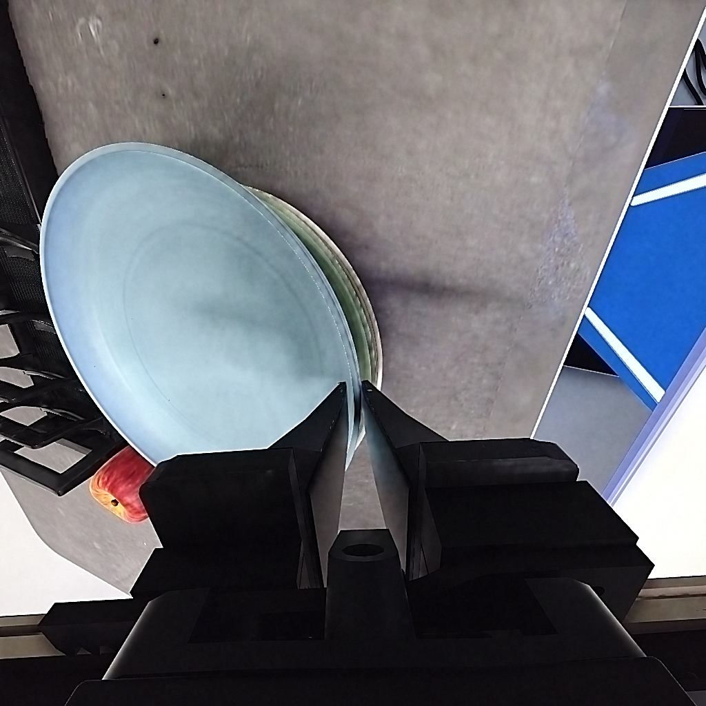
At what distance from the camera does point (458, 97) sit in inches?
5.39

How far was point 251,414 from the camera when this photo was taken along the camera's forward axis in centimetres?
18.5

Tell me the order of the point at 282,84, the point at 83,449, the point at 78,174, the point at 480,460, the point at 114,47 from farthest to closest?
the point at 83,449
the point at 114,47
the point at 282,84
the point at 78,174
the point at 480,460

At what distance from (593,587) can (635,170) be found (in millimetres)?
160

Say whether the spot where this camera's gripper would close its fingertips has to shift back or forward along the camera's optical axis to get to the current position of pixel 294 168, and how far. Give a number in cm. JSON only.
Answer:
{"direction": "forward", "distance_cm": 3.9}

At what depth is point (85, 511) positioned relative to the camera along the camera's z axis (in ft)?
1.576

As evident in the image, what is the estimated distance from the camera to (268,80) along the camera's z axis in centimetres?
16.0

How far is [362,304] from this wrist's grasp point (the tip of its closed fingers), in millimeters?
63

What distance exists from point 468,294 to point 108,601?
17.3cm

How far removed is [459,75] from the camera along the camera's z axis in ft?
0.439

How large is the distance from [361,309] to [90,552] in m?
0.734

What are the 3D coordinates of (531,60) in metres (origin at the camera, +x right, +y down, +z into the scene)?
(0.073, -0.121, 0.125)

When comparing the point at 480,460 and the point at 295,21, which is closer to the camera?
the point at 480,460

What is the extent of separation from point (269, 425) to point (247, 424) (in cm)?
1.7

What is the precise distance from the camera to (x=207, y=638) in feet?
0.112

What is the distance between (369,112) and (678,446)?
23.5 centimetres

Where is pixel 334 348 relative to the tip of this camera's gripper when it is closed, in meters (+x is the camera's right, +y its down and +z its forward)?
(-0.009, -0.020, 0.009)

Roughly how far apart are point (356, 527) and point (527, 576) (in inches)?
10.42

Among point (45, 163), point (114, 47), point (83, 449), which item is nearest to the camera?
point (114, 47)

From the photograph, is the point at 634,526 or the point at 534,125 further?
the point at 634,526

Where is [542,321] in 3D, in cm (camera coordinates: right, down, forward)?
(10.0, -1.7, 16.0)

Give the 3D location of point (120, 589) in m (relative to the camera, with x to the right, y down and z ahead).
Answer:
(-0.437, 0.445, 0.570)

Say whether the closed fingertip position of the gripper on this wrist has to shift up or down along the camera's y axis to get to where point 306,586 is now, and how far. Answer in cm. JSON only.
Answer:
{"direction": "down", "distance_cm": 2.8}

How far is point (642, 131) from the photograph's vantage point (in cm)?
12.2

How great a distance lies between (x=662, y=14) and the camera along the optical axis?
109 millimetres

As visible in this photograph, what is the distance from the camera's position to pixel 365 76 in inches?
5.72
